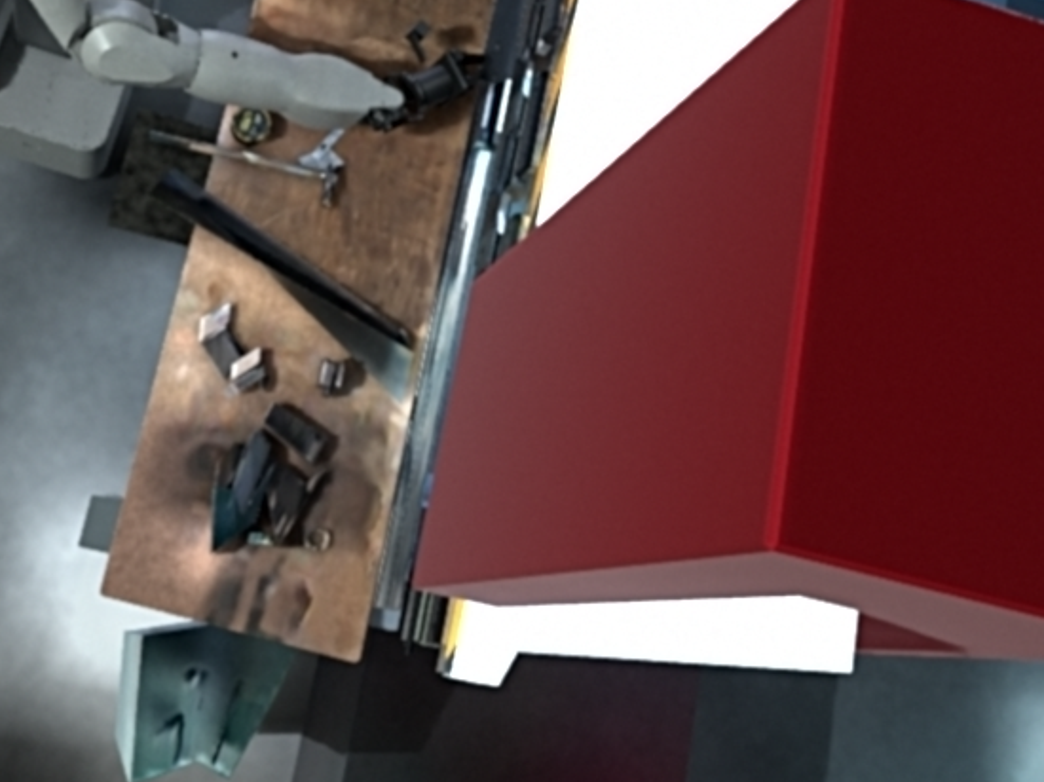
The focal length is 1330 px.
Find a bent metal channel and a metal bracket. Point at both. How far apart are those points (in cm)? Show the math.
Bent metal channel: pixel (335, 304), depth ~ 209.5 cm
Metal bracket: pixel (224, 355), depth ~ 203.9 cm
Difference in the image plane ~ 18.5 cm
Depth difference = 209.5 - 203.9 = 5.6 cm
Total distance = sqrt(difference in the image plane**2 + depth difference**2) = sqrt(18.5**2 + 5.6**2) = 19.3 cm
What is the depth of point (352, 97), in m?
2.045
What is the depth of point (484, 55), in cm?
219.4
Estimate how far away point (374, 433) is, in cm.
207.0
